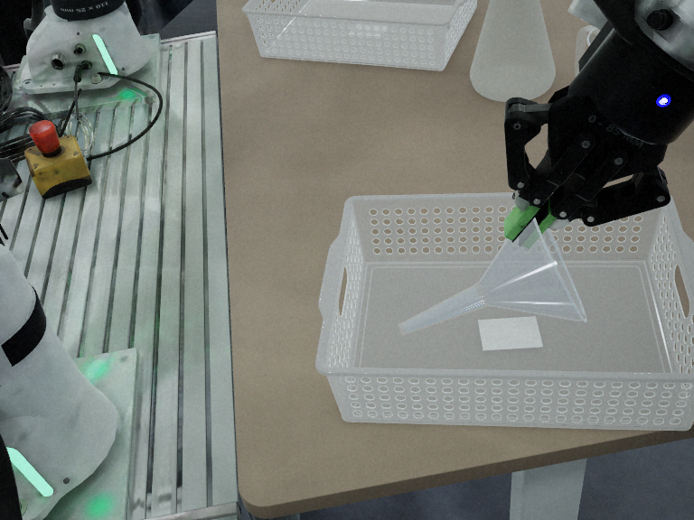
the surface at (265, 413)-the clear plastic funnel @ (543, 283) closer to camera ... The clear plastic funnel @ (543, 283).
the translucent white conical flask @ (502, 56) observed depth ... 92.4 centimeters.
the surface at (286, 412) → the clear plastic funnel @ (543, 283) length ... 23.5 centimeters.
the stop switch @ (52, 161) z distance from camera ... 113.4 centimeters.
distance the stop switch @ (52, 161) to the translucent white conical flask @ (502, 56) ... 64.7 centimeters.
sensor-to-surface at (276, 365) distance ... 68.7 centimeters.
the surface at (77, 126) depth value ... 130.7 centimeters.
